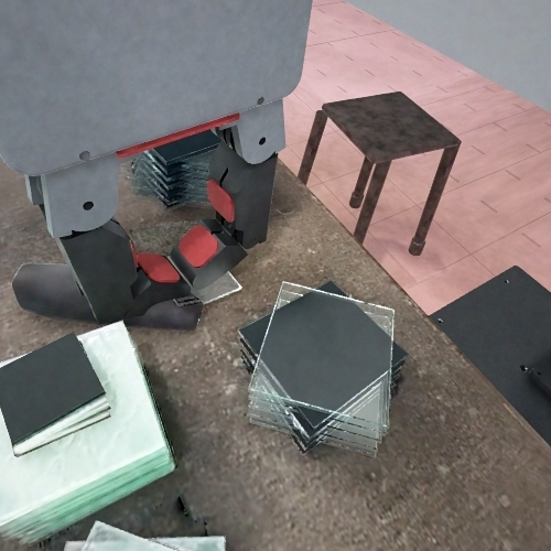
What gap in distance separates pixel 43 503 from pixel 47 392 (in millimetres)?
55

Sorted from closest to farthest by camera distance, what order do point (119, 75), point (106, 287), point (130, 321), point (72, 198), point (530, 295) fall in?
point (119, 75)
point (72, 198)
point (106, 287)
point (130, 321)
point (530, 295)

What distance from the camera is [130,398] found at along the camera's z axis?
244mm

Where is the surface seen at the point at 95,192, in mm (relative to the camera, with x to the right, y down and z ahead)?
(-98, -45, 215)

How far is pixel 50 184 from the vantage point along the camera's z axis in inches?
7.70

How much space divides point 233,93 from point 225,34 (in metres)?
0.032

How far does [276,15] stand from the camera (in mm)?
212

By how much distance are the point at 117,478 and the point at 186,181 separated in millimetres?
279

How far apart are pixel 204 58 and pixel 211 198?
13.4cm

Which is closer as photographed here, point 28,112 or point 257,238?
point 28,112

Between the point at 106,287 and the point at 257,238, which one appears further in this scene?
the point at 257,238

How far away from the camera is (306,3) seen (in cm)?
22.0

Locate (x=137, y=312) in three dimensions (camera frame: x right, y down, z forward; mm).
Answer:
(-108, 28, 311)

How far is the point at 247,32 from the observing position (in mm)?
208

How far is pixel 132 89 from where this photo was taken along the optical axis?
7.43 inches

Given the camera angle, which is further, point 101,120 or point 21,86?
point 101,120

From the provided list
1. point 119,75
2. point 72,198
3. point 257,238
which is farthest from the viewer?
point 257,238

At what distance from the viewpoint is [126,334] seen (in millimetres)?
267

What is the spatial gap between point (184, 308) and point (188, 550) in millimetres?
166

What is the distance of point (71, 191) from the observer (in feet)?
0.673

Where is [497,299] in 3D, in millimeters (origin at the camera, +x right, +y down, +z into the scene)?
(439, 46, 809)

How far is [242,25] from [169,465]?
263mm

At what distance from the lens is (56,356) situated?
23.3 centimetres
